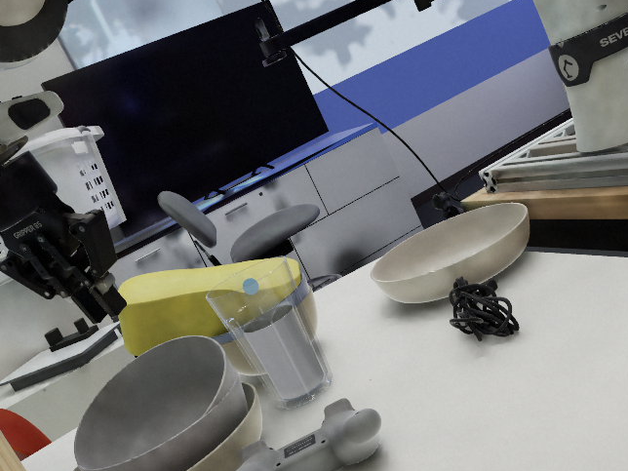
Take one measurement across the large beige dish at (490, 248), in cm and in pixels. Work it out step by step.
True size ≈ 20.1 cm
Edge pixels: (377, 286), (529, 225)
Size in the image = √((529 − 377)² + (286 − 225)²) = 164 px
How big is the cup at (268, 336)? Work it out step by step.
True size ≈ 16.5 cm
Edge pixels: (242, 270), (297, 406)
Size in the image = √((297 − 242)² + (406 − 270)²) = 147 px
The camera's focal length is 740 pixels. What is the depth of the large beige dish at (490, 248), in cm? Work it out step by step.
Depth = focal length × true size / size in the image = 740 × 20.1 / 164 = 90.7 cm
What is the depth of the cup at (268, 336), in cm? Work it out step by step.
Depth = focal length × true size / size in the image = 740 × 16.5 / 147 = 83.1 cm
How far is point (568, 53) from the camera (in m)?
0.90
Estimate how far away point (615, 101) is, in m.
0.89
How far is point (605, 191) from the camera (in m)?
0.91
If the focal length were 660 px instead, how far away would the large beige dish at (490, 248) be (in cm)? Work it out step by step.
Depth = focal length × true size / size in the image = 660 × 20.1 / 164 = 80.9 cm
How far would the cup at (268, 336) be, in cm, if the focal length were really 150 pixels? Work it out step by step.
Depth = focal length × true size / size in the image = 150 × 16.5 / 147 = 16.8 cm
